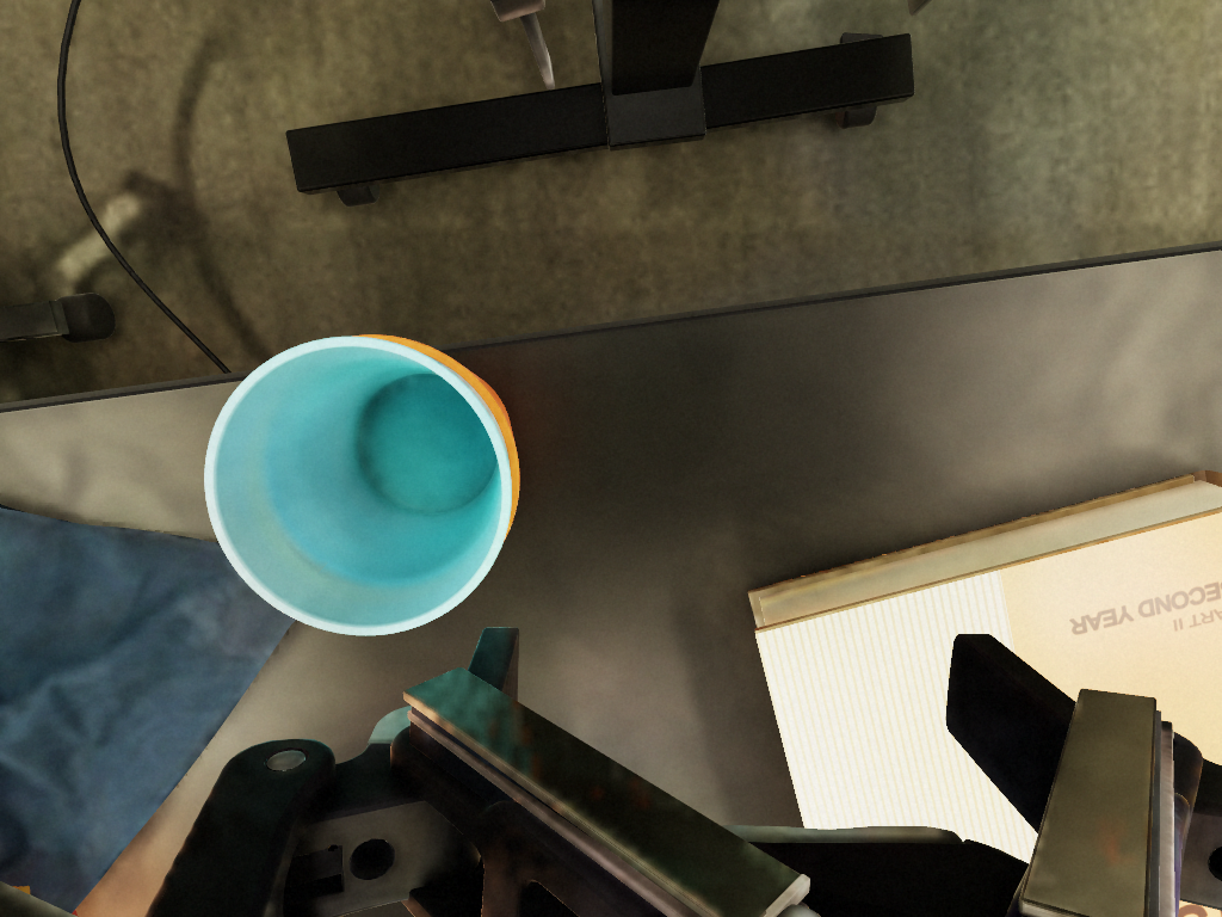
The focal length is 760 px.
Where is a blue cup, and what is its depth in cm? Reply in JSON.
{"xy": [397, 449], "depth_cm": 27.4}
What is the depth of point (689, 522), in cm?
30.4
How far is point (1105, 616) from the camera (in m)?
0.268
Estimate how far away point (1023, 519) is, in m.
0.302
